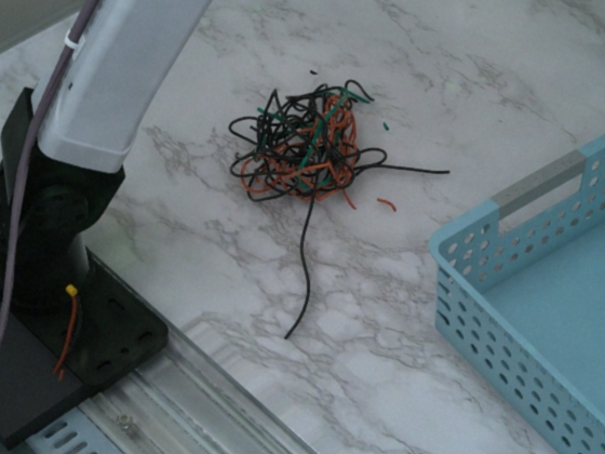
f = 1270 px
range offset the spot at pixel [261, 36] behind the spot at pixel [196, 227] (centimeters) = 15.1
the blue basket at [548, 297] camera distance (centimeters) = 91.6
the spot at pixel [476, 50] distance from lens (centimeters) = 110.4
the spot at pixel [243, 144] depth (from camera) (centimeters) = 102.7
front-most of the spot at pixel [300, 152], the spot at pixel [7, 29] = spot at pixel [300, 152]
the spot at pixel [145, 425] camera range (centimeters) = 85.0
